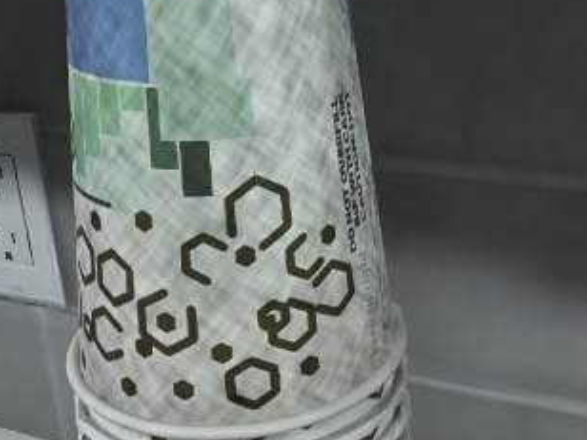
The picture puts point 485,223 at a depth of 41.3 cm.
Seen from the camera, point 498,140 lies at a depth of 39.6 cm.
Point 347,80 sits 21.7 cm from the camera.
The range from the camera to point 140,157 is 20.6 cm.
The distance from point 347,80 to point 182,199 is 4.6 cm.
